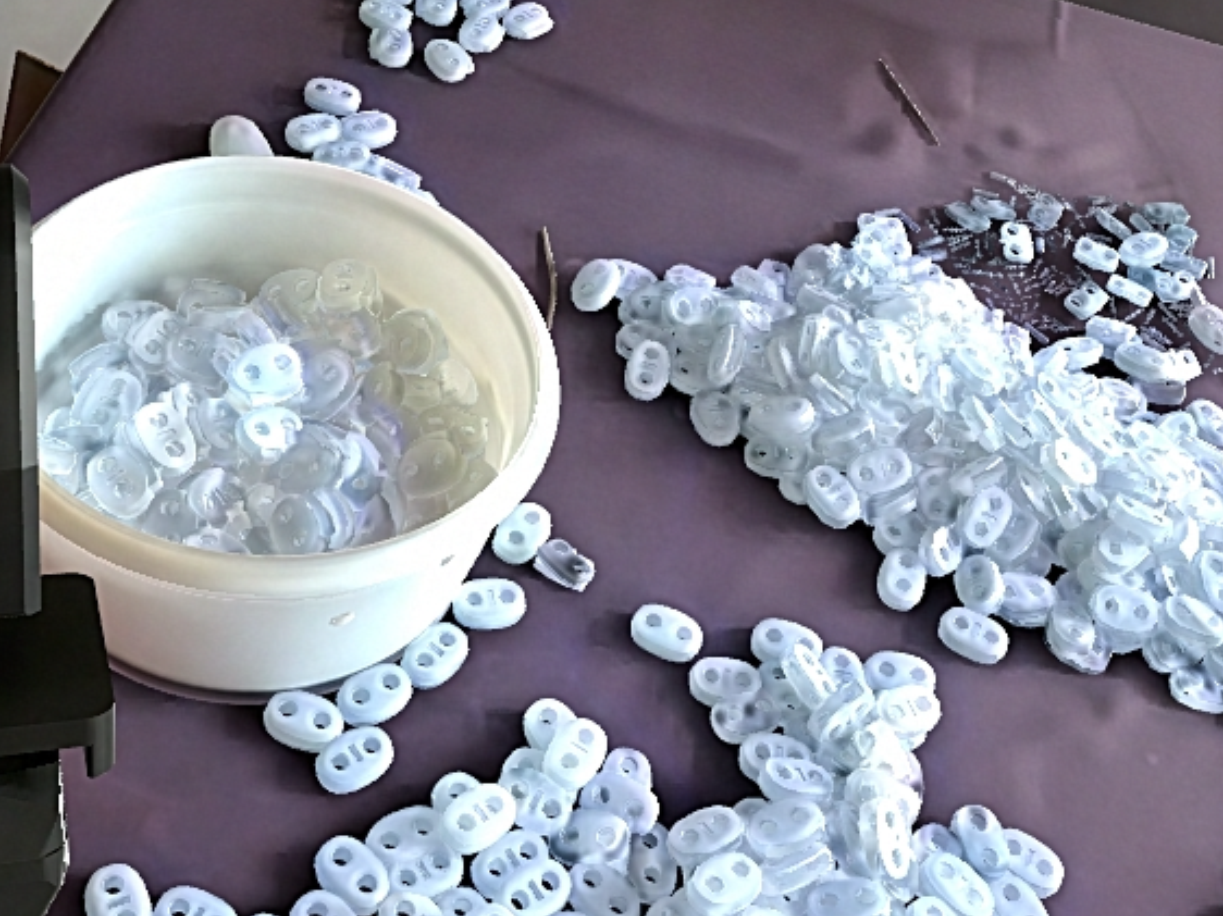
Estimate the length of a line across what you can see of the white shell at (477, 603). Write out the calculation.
Actual size: about 2.2 cm
Opposite edges: (453, 603), (523, 603)
Apparent size = 523 - 453 = 70 px
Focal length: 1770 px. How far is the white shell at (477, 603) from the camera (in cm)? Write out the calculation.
Distance = focal length * actual size / apparent size = 1770 * 2.2 / 70 = 55.6 cm
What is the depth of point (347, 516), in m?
0.499
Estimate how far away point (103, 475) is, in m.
0.497
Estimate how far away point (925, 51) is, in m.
0.837
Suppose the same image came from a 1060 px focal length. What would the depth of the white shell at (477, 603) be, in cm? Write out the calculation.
Distance = focal length * actual size / apparent size = 1060 * 2.2 / 70 = 33.3 cm
